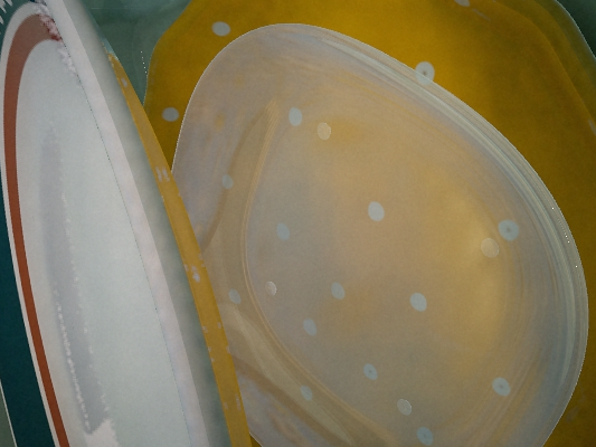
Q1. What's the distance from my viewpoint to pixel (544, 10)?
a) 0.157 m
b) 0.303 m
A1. a) 0.157 m

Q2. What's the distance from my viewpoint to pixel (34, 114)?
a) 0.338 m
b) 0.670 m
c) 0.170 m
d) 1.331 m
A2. c) 0.170 m

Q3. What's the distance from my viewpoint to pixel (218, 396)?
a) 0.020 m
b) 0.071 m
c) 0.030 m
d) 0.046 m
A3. b) 0.071 m

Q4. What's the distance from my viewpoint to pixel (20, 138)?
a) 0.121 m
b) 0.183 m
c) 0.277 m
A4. b) 0.183 m

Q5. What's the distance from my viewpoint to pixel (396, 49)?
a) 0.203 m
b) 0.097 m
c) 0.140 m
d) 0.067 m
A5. a) 0.203 m

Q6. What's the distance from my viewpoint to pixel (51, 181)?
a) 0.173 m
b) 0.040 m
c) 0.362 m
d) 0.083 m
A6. a) 0.173 m

